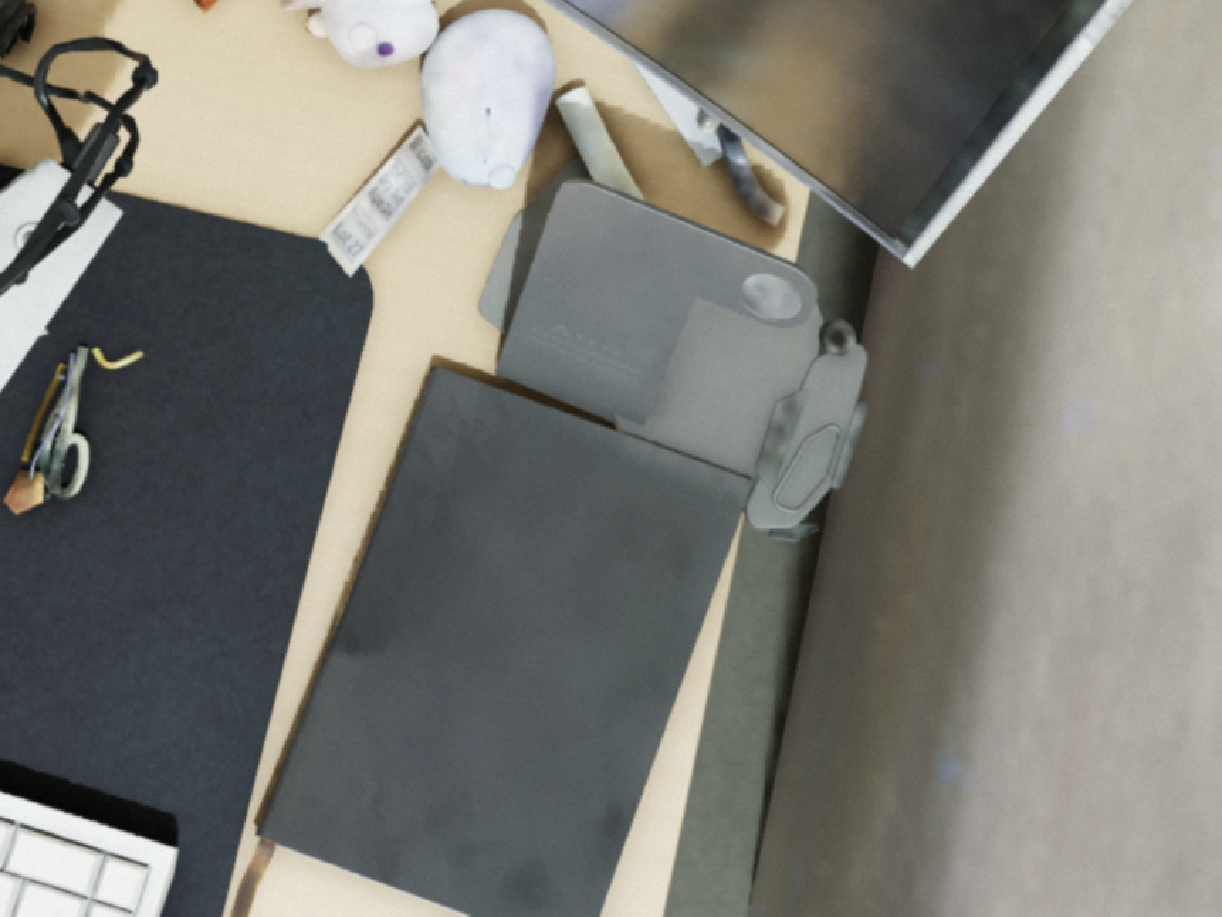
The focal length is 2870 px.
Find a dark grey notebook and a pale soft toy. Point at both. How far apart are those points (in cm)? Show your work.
Dark grey notebook: at (477, 797), depth ≈ 120.0 cm
Pale soft toy: at (483, 97), depth ≈ 124.8 cm
Difference in the image plane ≈ 29.4 cm
Depth difference = 124.8 − 120.0 = 4.8 cm
Straight-line distance = √(difference in the image plane² + depth difference²) = √(29.4² + 4.8²) = 29.8 cm
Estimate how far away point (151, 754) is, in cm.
121.3
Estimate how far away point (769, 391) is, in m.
1.24
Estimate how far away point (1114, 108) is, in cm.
123.2
